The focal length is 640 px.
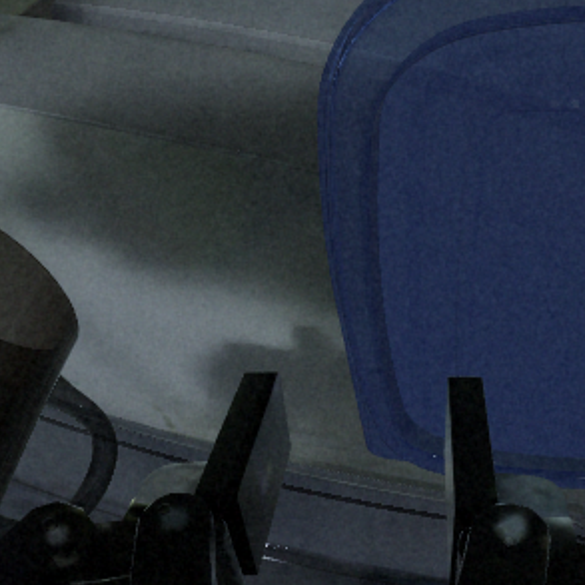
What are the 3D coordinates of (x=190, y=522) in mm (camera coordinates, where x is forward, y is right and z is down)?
(91, -16, 34)

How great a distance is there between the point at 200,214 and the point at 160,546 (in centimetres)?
7.2

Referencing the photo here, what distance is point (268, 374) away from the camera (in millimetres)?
128

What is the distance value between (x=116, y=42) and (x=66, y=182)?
1.37 inches

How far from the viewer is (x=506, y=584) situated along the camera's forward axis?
0.244ft

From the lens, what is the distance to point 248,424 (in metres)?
0.114

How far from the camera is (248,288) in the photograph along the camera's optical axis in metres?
0.151

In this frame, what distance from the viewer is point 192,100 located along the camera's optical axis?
12.8 centimetres

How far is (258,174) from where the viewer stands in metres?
0.122

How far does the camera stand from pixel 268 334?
0.540 ft

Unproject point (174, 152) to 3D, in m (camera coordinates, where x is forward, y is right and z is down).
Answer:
(0.123, -0.024, -0.027)

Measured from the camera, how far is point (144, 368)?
0.199 meters

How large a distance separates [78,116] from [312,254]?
0.188ft

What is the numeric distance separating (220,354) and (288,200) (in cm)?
6.7

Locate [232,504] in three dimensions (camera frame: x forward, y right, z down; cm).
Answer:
(9.9, -1.0, 3.4)

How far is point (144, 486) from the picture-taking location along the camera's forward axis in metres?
0.106
